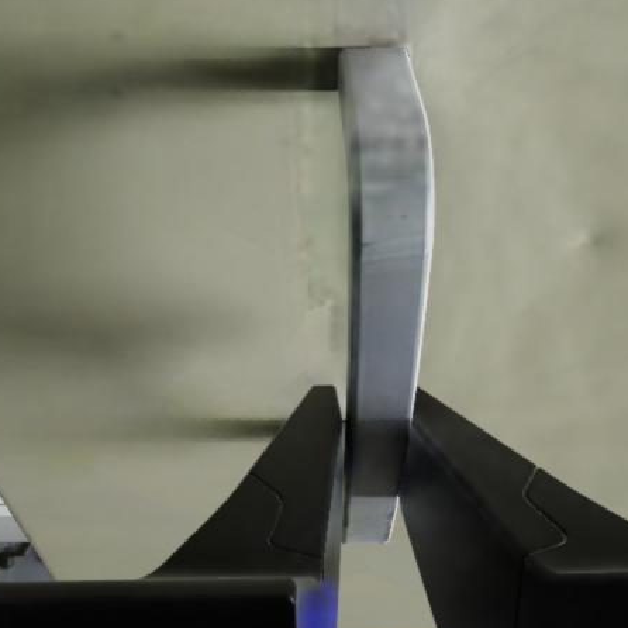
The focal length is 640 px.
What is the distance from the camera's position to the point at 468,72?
0.088 m

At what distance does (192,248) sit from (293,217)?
0.019 metres

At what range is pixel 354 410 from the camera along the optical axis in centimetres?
9.1

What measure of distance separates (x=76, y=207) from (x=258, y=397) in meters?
0.059

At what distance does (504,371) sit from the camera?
5.34 inches

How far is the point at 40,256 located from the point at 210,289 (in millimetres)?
31

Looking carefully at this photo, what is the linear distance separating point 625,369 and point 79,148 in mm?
114

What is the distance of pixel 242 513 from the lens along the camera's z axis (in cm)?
7.1

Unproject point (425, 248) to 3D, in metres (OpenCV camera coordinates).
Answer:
(0.012, -0.007, 0.072)

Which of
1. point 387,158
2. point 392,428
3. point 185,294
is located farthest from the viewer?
point 185,294

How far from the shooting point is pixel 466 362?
0.134m

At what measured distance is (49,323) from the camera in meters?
0.124

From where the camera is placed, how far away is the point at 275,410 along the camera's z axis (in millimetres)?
145

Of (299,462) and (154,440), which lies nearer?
(299,462)

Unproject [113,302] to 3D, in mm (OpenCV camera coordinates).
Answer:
(-38, -2, 120)

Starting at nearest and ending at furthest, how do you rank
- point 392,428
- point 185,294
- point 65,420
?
point 392,428 < point 185,294 < point 65,420

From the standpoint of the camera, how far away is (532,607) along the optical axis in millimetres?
63

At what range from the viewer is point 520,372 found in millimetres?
136

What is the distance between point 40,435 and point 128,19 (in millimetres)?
106

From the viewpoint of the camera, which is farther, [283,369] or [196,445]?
[196,445]

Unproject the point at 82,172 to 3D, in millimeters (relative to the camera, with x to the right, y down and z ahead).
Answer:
(-37, -23, 99)

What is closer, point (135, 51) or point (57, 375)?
point (135, 51)

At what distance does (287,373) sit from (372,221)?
0.230ft
